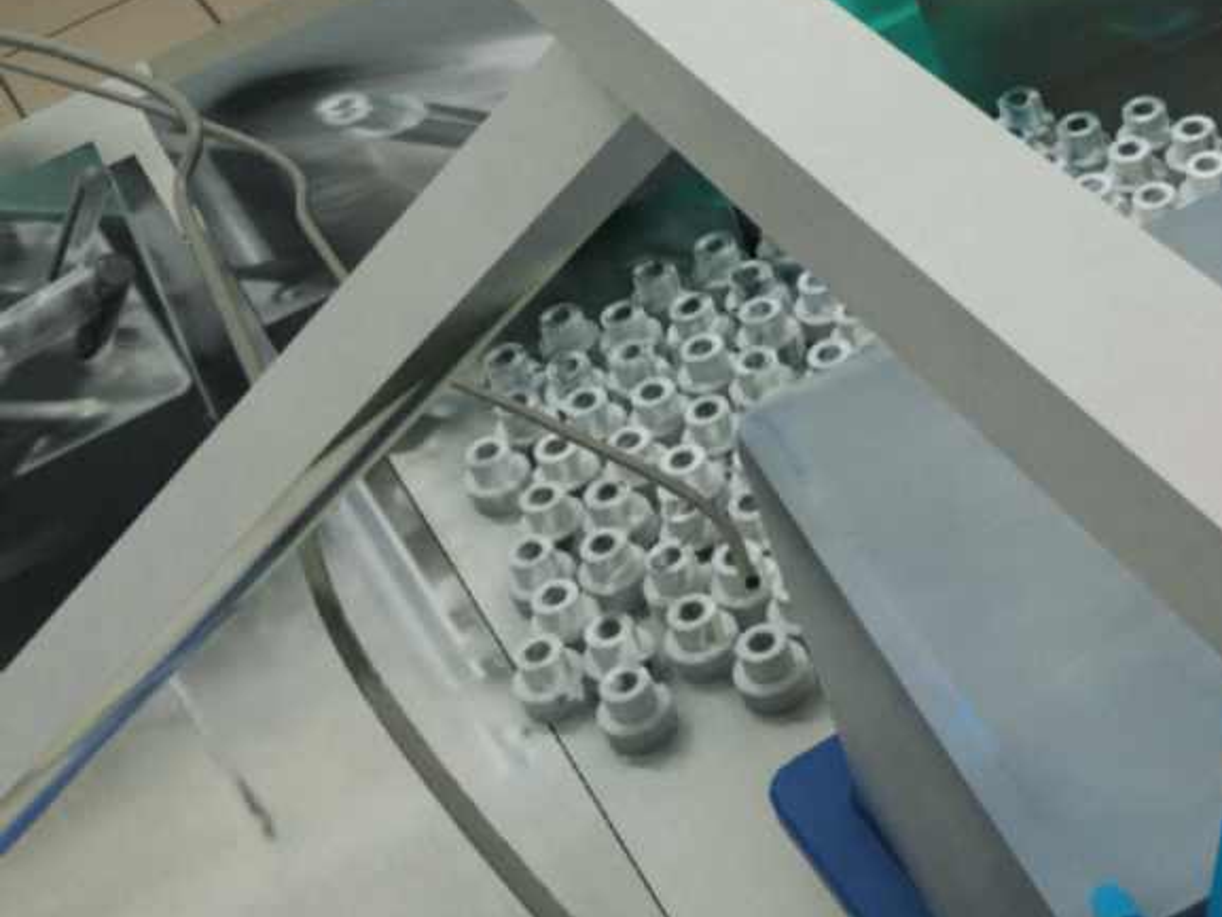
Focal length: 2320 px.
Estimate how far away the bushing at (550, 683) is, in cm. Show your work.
Physical size ≈ 3.5 cm
Edge pixels: (534, 635), (563, 720)
Size in pixels = √((563 − 534)² + (720 − 635)²) = 90 px
Depth = focal length × physical size / size in pixels = 2320 × 3.5 / 90 = 90.2 cm
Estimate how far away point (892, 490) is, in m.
0.596
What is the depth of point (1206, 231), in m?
0.645
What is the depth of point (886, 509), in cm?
59.1
